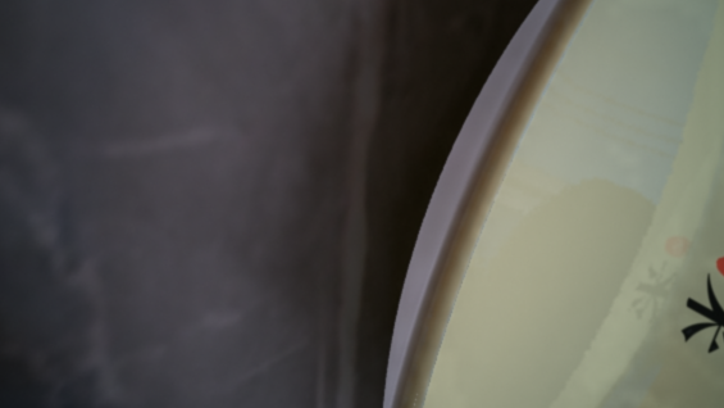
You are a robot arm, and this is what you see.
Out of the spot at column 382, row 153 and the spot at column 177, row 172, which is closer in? The spot at column 177, row 172
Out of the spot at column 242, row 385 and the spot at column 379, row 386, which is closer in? The spot at column 242, row 385
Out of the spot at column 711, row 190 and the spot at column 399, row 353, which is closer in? The spot at column 399, row 353
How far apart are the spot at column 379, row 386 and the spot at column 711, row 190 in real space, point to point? 9.0 centimetres
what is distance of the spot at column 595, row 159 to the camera 14.5 centimetres
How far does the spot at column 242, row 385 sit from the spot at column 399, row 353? 2.1 centimetres
